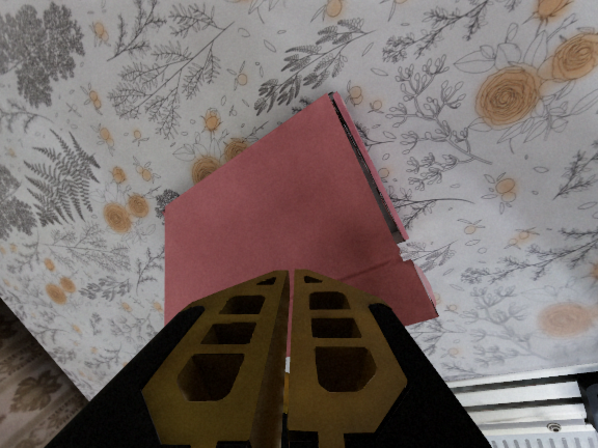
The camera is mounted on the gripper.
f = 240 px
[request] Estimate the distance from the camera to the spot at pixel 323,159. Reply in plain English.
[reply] 158mm, roughly.
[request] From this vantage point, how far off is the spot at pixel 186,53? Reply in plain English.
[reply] About 216mm from the camera.
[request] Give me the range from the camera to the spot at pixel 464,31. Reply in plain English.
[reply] That's 162mm.
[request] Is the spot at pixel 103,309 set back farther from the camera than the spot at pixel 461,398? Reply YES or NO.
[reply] YES.
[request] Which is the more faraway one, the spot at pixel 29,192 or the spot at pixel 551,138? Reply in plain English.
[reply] The spot at pixel 29,192 is farther.
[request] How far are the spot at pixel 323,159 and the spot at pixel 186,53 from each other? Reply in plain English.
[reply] I get 171mm.
